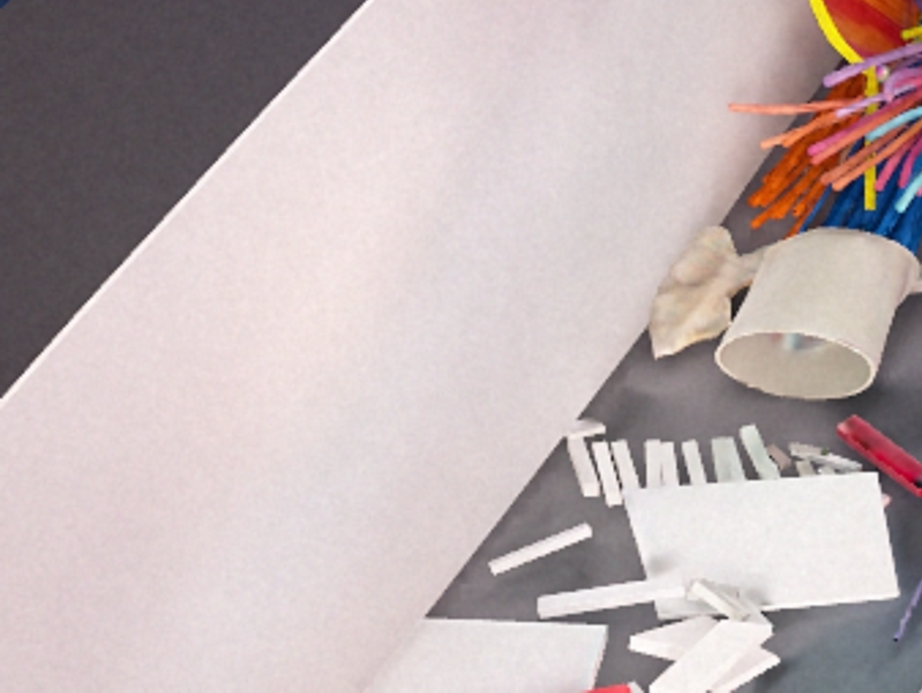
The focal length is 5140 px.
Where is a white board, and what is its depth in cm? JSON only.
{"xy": [827, 525], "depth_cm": 363.7}
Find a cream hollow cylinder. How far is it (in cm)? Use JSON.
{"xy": [776, 345], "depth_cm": 380.1}
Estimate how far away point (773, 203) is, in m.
3.943
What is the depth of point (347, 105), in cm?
347.6
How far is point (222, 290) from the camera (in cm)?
337.8
